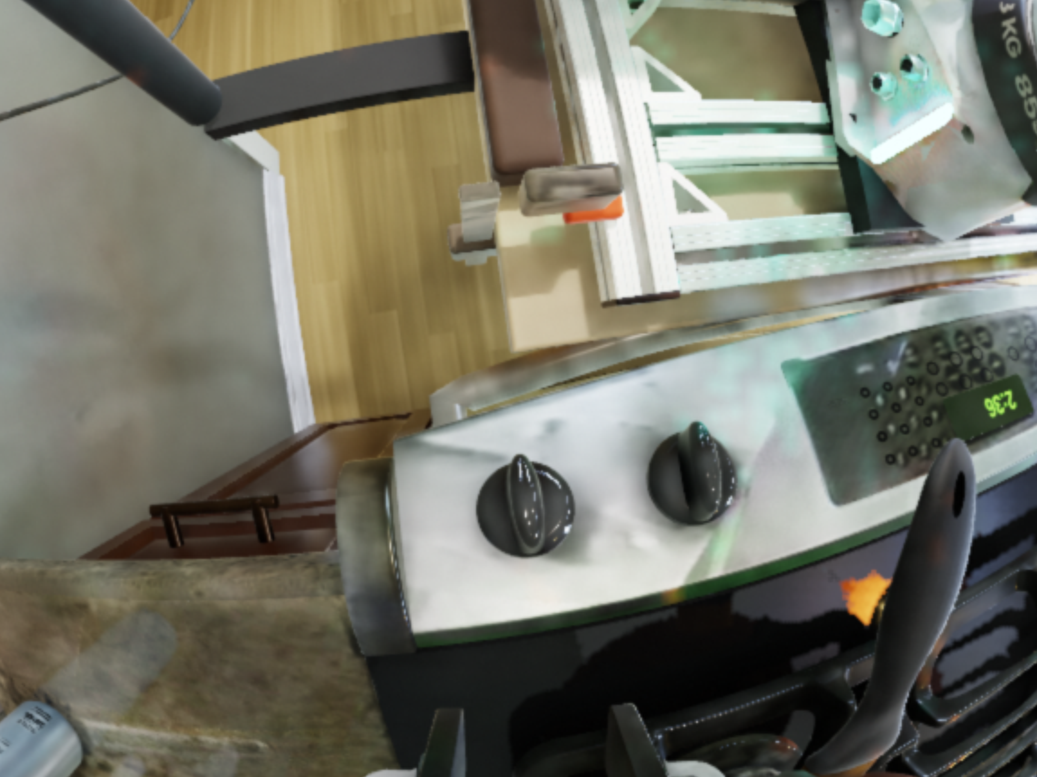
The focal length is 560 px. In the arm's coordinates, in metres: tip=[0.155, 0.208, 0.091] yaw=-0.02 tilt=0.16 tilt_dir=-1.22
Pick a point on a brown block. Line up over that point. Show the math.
Brown block: pixel (513, 101)
Where the gripper would land: (506, 558)
Error right in the image ≈ 0.005 m
Error up in the image ≈ 0.231 m
Image right, in the arm's axes = (cos(yaw), sin(yaw)) = (cos(-0.02), sin(-0.02)) = (1.000, -0.020)
Image up, in the arm's axes = (-sin(yaw), cos(yaw)) = (0.020, 1.000)
Move = error right × image right + error up × image up = 0.005 × (1.000, -0.020) + 0.231 × (0.020, 1.000) = (0.010, 0.231) m
Target = tip + move = (0.155, 0.208) + (0.010, 0.231) = (0.165, 0.439) m
Distance to move = √(0.010² + 0.231²) = 0.231 m
Already lined up (within 0.02 m)? 0.231 ≥ 0.02, so no
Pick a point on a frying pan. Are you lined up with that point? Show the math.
Frying pan: pixel (940, 530)
Where the gripper would land: (506, 558)
Error right in the image ≈ 0.131 m
Error up in the image ≈ 0.042 m
Image right, in the arm's axes = (cos(yaw), sin(yaw)) = (cos(-0.02), sin(-0.02)) = (1.000, -0.020)
Image up, in the arm's axes = (-sin(yaw), cos(yaw)) = (0.020, 1.000)
Move = error right × image right + error up × image up = 0.131 × (1.000, -0.020) + 0.042 × (0.020, 1.000) = (0.132, 0.039) m
Target = tip + move = (0.155, 0.208) + (0.132, 0.039) = (0.287, 0.247) m
Distance to move = √(0.132² + 0.039²) = 0.138 m
Lined up (within 0.02 m)? 0.138 ≥ 0.02, so no
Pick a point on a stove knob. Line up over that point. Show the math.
Stove knob: pixel (536, 493)
Where the gripper would land: (506, 558)
Error right in the image ≈ 0.012 m
Error up in the image ≈ 0.035 m
Image right, in the arm's axes = (cos(yaw), sin(yaw)) = (cos(-0.02), sin(-0.02)) = (1.000, -0.020)
Image up, in the arm's axes = (-sin(yaw), cos(yaw)) = (0.020, 1.000)
Move = error right × image right + error up × image up = 0.012 × (1.000, -0.020) + 0.035 × (0.020, 1.000) = (0.013, 0.035) m
Target = tip + move = (0.155, 0.208) + (0.013, 0.035) = (0.168, 0.243) m
Distance to move = √(0.013² + 0.035²) = 0.037 m
Already lined up (within 0.02 m)? 0.037 ≥ 0.02, so no
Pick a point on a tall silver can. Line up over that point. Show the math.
Tall silver can: pixel (45, 743)
Where the gripper would land: (506, 558)
Error right in the image ≈ -0.278 m
Error up in the image ≈ -0.142 m
Image right, in the arm's axes = (cos(yaw), sin(yaw)) = (cos(-0.02), sin(-0.02)) = (1.000, -0.020)
Image up, in the arm's axes = (-sin(yaw), cos(yaw)) = (0.020, 1.000)
Move = error right × image right + error up × image up = -0.278 × (1.000, -0.020) + (-0.142) × (0.020, 1.000) = (-0.281, -0.136) m
Target = tip + move = (0.155, 0.208) + (-0.281, -0.136) = (-0.126, 0.072) m
Distance to move = √((-0.281)² + (-0.136)²) = 0.312 m
Already lined up (within 0.02 m)? 0.312 ≥ 0.02, so no
